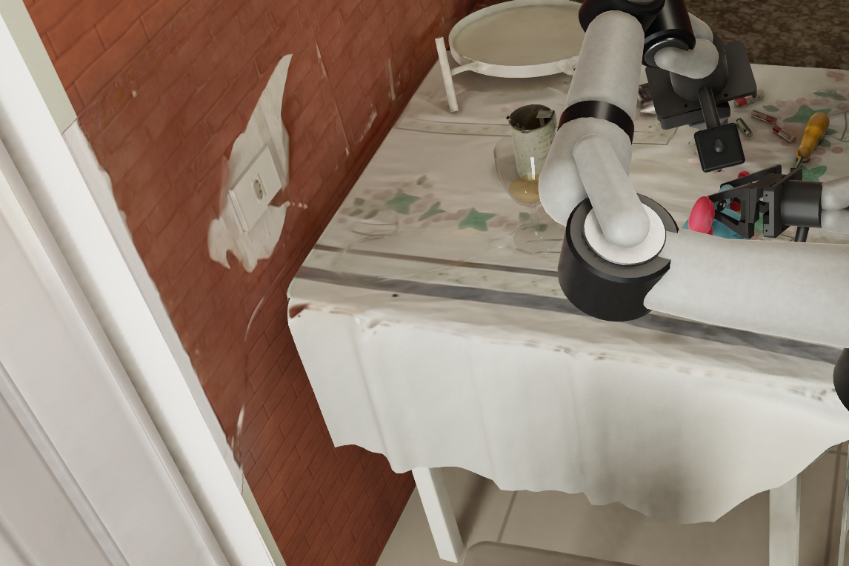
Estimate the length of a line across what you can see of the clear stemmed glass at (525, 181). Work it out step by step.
Real size: about 18.7 cm
Opposite edges: (520, 130), (534, 253)
Apparent size = sqrt((534 - 520)^2 + (253 - 130)^2) = 124 px
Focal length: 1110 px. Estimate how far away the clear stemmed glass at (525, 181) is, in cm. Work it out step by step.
Distance = focal length * real size / apparent size = 1110 * 18.7 / 124 = 167.4 cm
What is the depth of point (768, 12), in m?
2.003
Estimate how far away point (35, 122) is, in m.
1.341
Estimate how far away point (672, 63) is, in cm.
104.9
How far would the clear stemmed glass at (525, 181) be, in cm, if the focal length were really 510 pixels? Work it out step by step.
Distance = focal length * real size / apparent size = 510 * 18.7 / 124 = 76.9 cm
